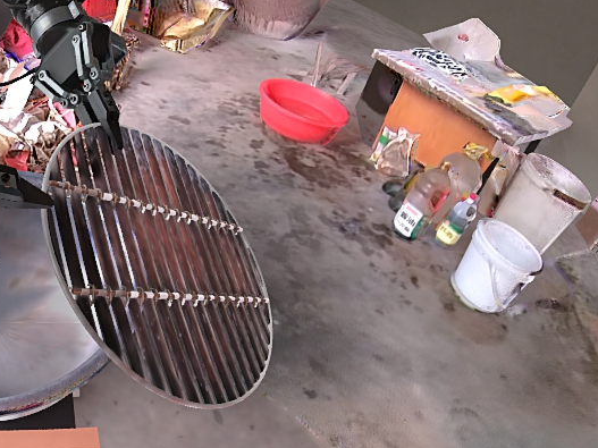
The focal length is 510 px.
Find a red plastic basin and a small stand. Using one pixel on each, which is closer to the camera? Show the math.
Red plastic basin: pixel (287, 117), depth ~ 181.7 cm
Small stand: pixel (47, 433), depth ~ 50.9 cm
Comparison: 50.9 < 181.7
Closer: small stand
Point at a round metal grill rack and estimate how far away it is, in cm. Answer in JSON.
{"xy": [86, 189], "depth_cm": 36.8}
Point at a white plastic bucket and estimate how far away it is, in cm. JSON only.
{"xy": [487, 285], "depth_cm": 148.8}
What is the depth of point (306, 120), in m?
1.797
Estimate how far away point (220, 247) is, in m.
0.514
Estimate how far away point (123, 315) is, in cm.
35.3
